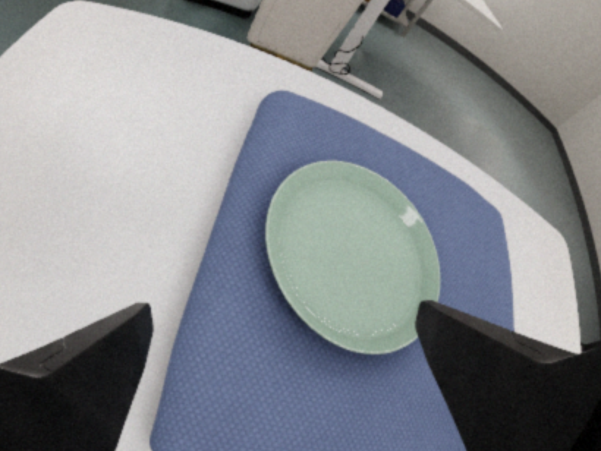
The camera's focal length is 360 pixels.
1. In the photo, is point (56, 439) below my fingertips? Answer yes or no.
Yes.
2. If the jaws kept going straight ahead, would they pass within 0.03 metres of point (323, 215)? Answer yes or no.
No.
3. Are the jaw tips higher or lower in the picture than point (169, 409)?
Higher.
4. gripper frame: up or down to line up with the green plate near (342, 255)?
down
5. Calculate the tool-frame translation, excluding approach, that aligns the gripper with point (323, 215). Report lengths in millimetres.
56 to the right, 22 down
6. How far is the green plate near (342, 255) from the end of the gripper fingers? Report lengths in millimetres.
239
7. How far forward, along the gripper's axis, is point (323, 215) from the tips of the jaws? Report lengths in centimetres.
24.4
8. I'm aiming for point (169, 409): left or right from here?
left
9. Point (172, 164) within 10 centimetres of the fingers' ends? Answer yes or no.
No.
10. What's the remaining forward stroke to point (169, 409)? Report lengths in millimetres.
104
